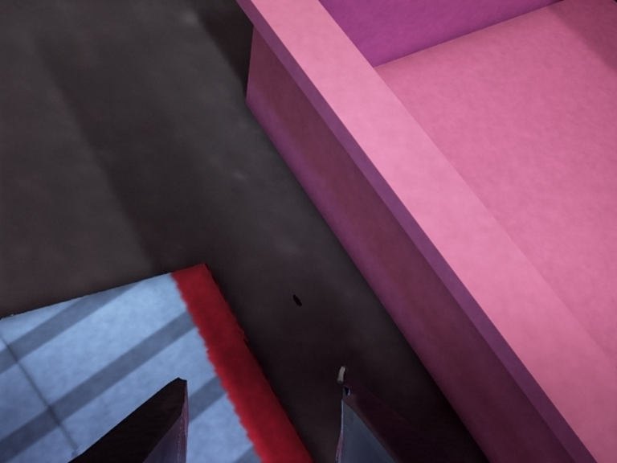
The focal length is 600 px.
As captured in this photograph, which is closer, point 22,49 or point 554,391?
point 554,391

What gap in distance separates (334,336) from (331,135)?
76mm

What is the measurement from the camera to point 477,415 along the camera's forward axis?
0.688 feet

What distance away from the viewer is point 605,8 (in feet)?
1.164

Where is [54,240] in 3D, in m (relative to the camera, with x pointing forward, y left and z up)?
(0.231, 0.098, -0.004)

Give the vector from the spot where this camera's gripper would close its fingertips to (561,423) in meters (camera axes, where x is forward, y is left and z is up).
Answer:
(0.014, -0.072, -0.010)

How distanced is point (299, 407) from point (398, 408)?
1.45 inches

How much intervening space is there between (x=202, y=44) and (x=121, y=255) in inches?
4.73

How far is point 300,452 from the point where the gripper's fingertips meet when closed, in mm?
79

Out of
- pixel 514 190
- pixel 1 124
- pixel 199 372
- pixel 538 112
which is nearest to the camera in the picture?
pixel 199 372

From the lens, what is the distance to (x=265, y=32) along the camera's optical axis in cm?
20.2

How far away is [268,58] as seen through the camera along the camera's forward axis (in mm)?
240

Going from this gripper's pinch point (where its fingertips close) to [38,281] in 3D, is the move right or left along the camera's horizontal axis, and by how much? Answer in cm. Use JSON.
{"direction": "left", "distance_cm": 9.0}

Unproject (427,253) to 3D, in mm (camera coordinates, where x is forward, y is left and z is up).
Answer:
(170, -34, -6)

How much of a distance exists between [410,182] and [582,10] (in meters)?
0.247

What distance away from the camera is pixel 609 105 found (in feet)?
1.027

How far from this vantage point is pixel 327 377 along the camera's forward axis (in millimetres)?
222

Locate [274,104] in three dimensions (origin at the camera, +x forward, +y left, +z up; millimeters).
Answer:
(253, 14, 54)

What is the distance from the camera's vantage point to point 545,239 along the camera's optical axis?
26.4cm

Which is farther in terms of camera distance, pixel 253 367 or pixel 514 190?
pixel 514 190

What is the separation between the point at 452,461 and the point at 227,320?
138mm

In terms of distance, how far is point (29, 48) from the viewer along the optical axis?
0.276 metres

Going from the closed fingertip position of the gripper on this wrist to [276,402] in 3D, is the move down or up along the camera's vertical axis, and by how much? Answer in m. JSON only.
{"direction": "down", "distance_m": 0.022}

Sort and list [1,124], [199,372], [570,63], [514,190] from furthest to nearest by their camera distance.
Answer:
[570,63]
[514,190]
[1,124]
[199,372]

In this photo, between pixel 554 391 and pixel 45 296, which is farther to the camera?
pixel 45 296

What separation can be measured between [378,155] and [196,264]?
9.4 cm

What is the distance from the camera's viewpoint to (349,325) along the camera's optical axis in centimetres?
23.3
